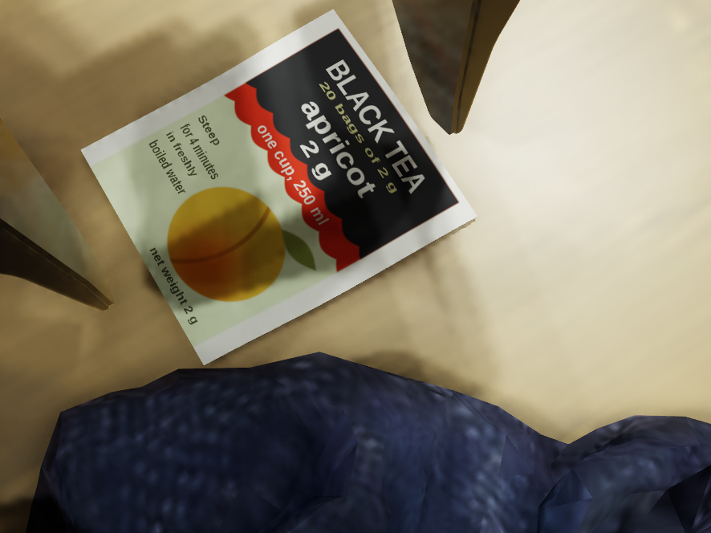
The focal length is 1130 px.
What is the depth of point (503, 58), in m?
0.256
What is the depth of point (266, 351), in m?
0.238
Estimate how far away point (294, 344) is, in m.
0.238
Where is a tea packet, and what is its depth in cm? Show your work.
Pixel: (259, 236)
Edge pixels: (143, 260), (406, 110)
Size in the image = √((406 − 143)² + (260 − 110)²) = 303 px
True size ≈ 6.6 cm
Depth = focal length × true size / size in the image = 1130 × 6.6 / 303 = 24.6 cm
